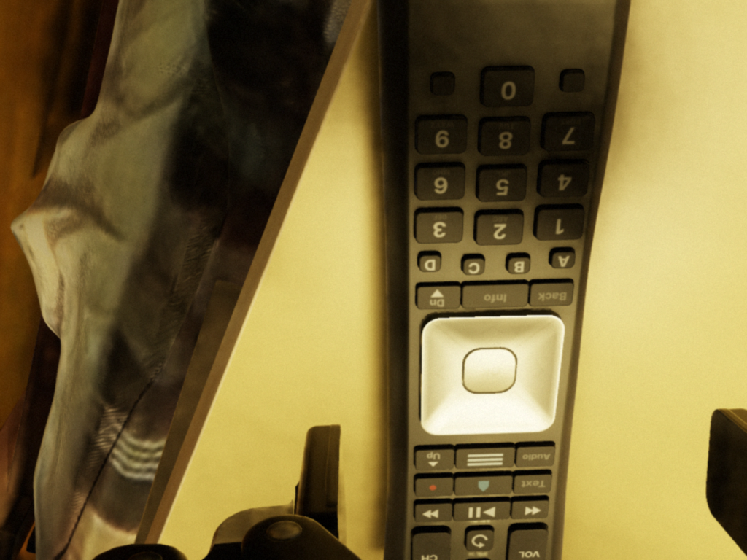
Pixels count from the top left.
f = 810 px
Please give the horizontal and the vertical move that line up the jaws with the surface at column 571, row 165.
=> 0.011m right, 0.055m up.
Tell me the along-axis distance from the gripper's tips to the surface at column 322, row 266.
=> 0.048m.
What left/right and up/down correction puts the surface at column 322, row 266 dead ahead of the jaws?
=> 0.042m left, 0.027m up.
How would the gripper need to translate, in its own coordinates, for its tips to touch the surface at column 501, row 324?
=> 0.000m left, 0.018m up, 0.024m forward.
